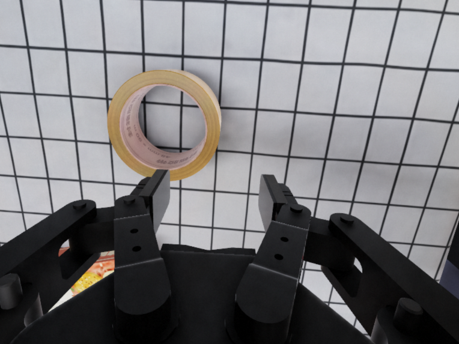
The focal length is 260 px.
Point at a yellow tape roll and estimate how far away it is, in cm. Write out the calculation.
Position in the image: (125, 135)
Edge pixels: (107, 114), (219, 132)
Apparent size = sqrt((219 - 107)^2 + (132 - 114)^2) = 113 px
Physical size ≈ 9.8 cm
Distance = focal length * physical size / apparent size = 260 * 9.8 / 113 = 22.5 cm
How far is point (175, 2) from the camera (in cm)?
24.0
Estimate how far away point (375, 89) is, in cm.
25.2
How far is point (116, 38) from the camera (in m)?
0.252
